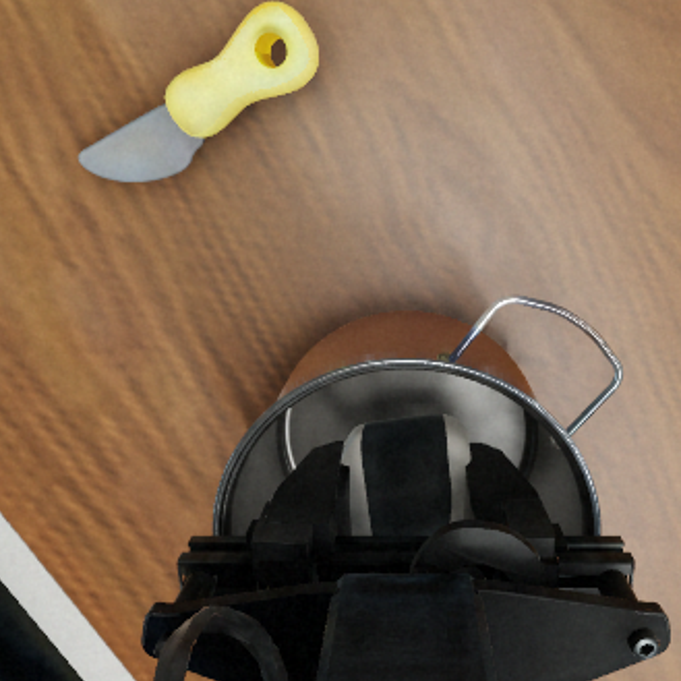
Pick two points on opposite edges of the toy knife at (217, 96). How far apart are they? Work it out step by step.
Physical size: about 7.3 cm
Edge pixels: (118, 180), (305, 24)
Size in pixels = sqrt((305 - 118)^2 + (180 - 24)^2) = 244 px
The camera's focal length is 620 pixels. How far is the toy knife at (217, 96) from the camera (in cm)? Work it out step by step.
Distance from the camera = focal length * physical size / size in pixels = 620 * 7.3 / 244 = 18.5 cm
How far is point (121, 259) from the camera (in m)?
0.202
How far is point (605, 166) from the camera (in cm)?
19.4
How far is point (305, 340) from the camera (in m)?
0.209
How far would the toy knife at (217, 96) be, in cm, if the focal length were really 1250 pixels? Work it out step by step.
Distance from the camera = focal length * physical size / size in pixels = 1250 * 7.3 / 244 = 37.4 cm
